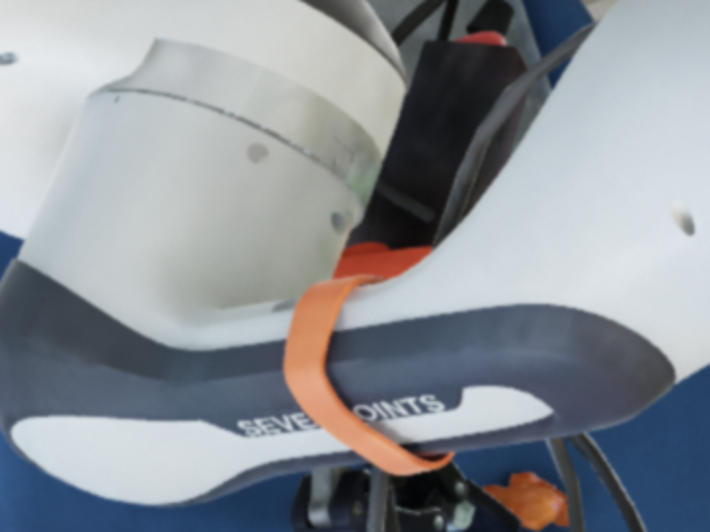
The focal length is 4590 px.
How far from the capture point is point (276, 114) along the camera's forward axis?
1.440m

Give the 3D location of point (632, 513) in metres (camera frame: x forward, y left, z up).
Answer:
(1.534, -0.093, -0.083)

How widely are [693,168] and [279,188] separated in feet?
0.665

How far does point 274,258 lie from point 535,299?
149mm

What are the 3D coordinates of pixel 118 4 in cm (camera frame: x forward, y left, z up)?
(146.4, 7.6, 8.3)

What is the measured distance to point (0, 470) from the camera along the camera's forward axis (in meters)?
1.722

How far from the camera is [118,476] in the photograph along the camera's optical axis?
1.436 meters

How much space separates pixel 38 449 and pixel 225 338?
8.9cm

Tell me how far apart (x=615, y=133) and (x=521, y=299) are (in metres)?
0.056

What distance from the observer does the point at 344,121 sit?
4.768ft

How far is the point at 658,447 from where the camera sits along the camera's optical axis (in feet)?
5.771

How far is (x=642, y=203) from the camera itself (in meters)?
1.285

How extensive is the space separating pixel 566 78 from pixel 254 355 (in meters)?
0.134

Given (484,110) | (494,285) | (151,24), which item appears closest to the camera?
(494,285)

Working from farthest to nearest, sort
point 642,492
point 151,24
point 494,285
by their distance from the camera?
point 642,492, point 151,24, point 494,285

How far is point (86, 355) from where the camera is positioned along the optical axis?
1407 mm

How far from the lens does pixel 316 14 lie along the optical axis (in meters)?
1.453

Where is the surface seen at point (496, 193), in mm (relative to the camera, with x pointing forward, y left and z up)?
(1323, -41, 21)

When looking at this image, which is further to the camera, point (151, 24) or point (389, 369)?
point (151, 24)

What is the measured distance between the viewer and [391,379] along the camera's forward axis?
1.341 metres

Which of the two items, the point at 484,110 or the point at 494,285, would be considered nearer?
the point at 494,285

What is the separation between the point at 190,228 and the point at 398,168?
0.164 m

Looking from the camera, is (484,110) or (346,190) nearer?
(346,190)
